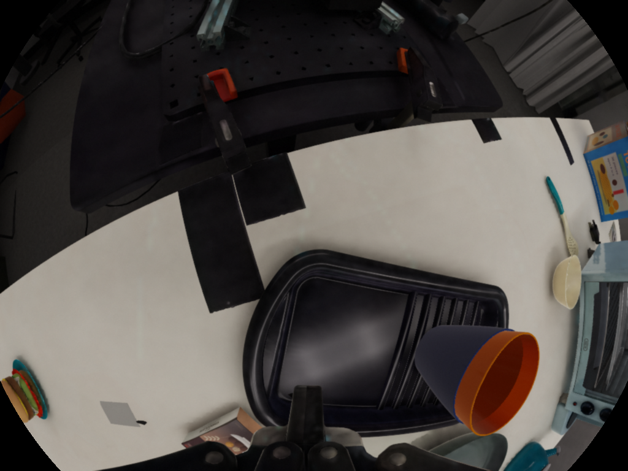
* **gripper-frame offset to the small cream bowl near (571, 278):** 0.42 meters right; 0.01 meters up; 0.13 meters forward
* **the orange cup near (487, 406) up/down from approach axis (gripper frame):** 0.06 meters down
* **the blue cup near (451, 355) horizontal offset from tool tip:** 0.10 meters right
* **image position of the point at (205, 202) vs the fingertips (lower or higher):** higher
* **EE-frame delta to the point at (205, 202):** 0.09 meters left; 0.10 meters up; 0.09 meters forward
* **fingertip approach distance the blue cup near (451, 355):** 0.04 meters
